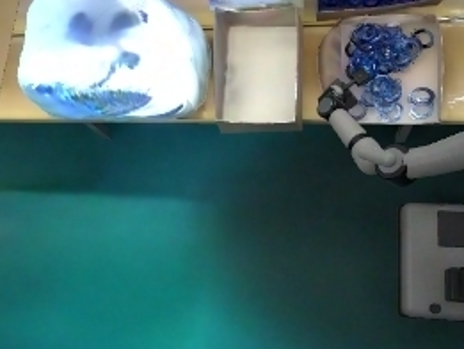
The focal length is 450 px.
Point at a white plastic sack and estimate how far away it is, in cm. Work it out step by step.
Position in the image: (100, 72)
Opposite edges: (23, 48), (209, 48)
Apparent size = 209 - 23 = 186 px
Physical size ≈ 60.7 cm
Depth = focal length · physical size / apparent size = 450 · 60.7 / 186 = 146.9 cm
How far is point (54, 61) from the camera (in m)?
1.411
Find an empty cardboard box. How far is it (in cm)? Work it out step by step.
Position in the image: (244, 77)
Opposite edges: (213, 64), (301, 60)
Apparent size = √((301 - 213)² + (64 - 60)²) = 88 px
Physical size ≈ 29.6 cm
Depth = focal length · physical size / apparent size = 450 · 29.6 / 88 = 151.4 cm
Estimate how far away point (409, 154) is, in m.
1.010
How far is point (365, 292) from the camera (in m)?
2.064
